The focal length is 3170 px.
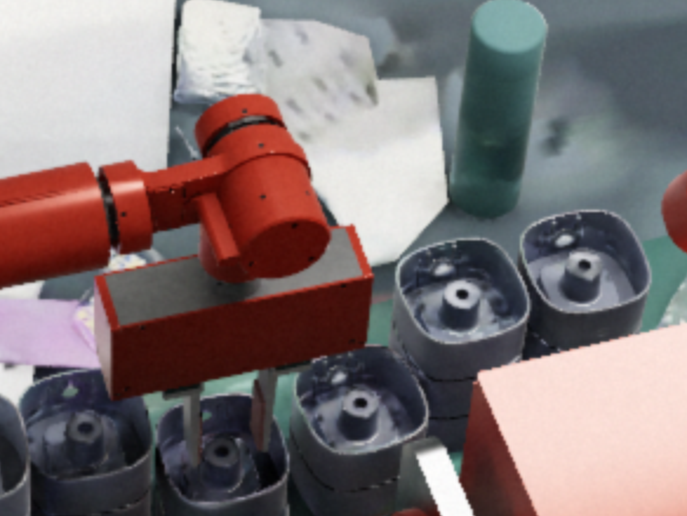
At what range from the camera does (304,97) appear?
2344 millimetres

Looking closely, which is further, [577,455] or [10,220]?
[10,220]

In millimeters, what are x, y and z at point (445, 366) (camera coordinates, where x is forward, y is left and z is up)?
(2074, -67, -71)

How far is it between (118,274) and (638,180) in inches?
21.84

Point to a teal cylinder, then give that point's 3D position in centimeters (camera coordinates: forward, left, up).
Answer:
(481, 140), at (222.5, -9.7, 8.3)

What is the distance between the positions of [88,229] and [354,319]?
26.2cm

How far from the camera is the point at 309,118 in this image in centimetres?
233.1

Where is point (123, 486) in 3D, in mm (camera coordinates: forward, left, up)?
(1993, 138, -143)

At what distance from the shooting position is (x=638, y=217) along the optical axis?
230.3cm

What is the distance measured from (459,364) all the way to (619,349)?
0.48 metres

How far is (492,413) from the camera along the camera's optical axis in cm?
156.7

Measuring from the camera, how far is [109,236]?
174.4 cm

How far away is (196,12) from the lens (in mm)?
2373

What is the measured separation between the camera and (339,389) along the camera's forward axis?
2.13 meters

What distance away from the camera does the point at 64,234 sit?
67.94 inches

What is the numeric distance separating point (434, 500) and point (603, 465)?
0.09 meters

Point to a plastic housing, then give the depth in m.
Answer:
(467, 328), 2.095 m
